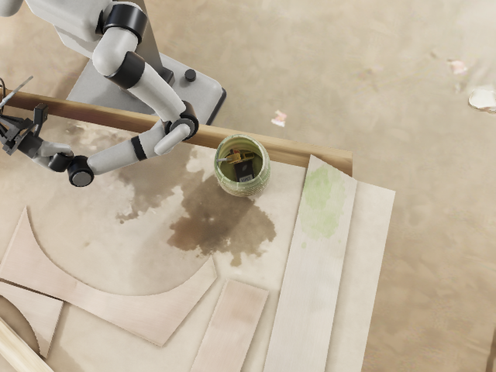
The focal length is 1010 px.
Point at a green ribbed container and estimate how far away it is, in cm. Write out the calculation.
Position in the image: (232, 142)
Edge pixels: (213, 165), (270, 165)
Span in pixels = 270 - 213 = 57 px
True span ≈ 15.2 cm
Distance from the camera = focal length × true span / span in pixels = 1010 × 15.2 / 57 = 269.3 cm
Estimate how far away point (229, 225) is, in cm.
284.9
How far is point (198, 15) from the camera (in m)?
3.804
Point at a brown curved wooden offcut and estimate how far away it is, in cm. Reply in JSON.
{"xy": [145, 314], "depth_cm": 279.5}
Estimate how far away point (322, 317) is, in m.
2.783
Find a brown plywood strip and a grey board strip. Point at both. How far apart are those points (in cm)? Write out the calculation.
Brown plywood strip: pixel (239, 316), depth ≈ 278.3 cm
Grey board strip: pixel (315, 290), depth ≈ 279.8 cm
Offset in the image plane ≈ 22.4 cm
Depth offset = 279.8 - 278.3 = 1.5 cm
Total distance = √(offset in the image plane² + depth offset²) = √(22.4² + 1.5²) = 22.5 cm
